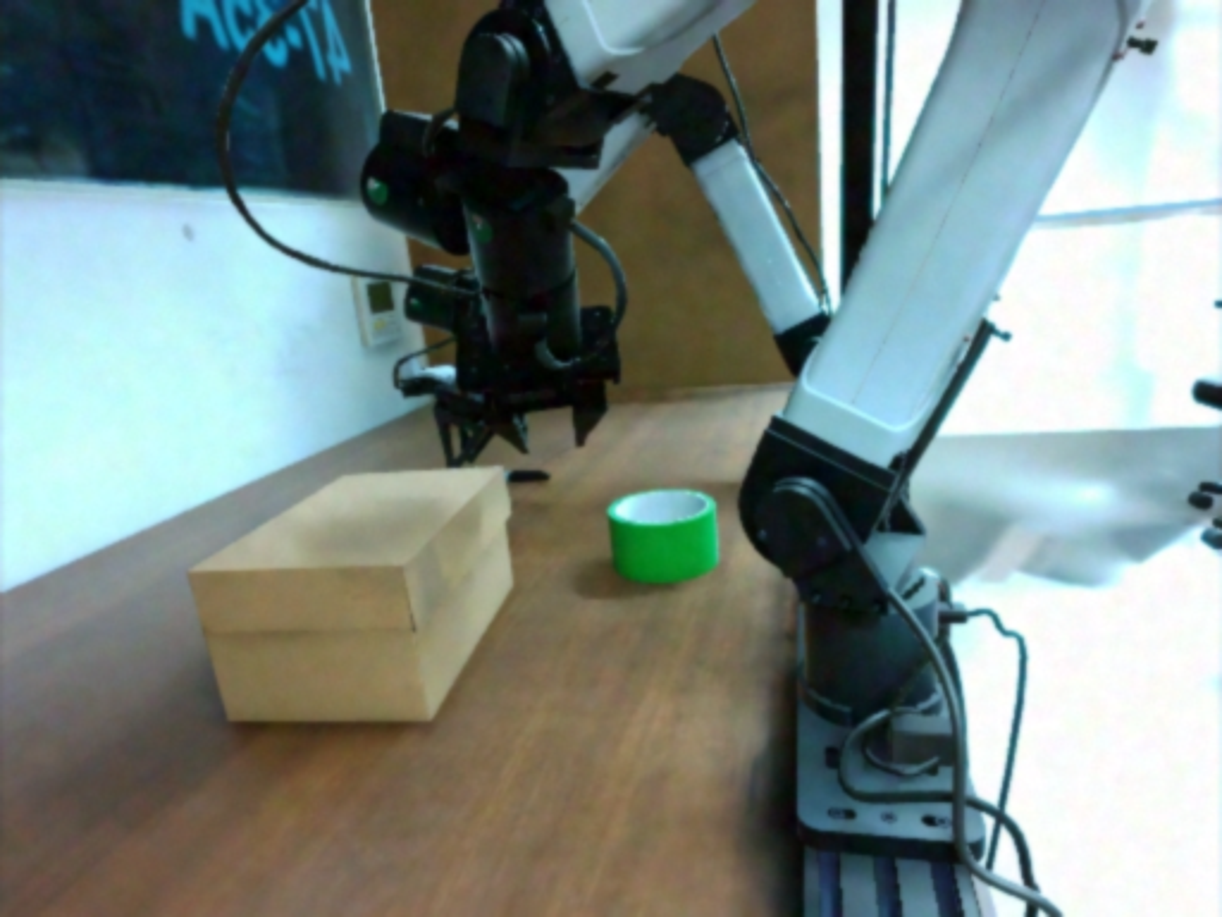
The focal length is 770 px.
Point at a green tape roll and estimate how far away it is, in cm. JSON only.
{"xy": [652, 531], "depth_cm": 59.9}
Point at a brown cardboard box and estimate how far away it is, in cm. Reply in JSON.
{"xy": [309, 617], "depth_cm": 44.1}
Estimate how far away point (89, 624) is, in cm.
63.7
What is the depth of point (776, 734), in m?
0.411
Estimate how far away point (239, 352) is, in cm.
103.9
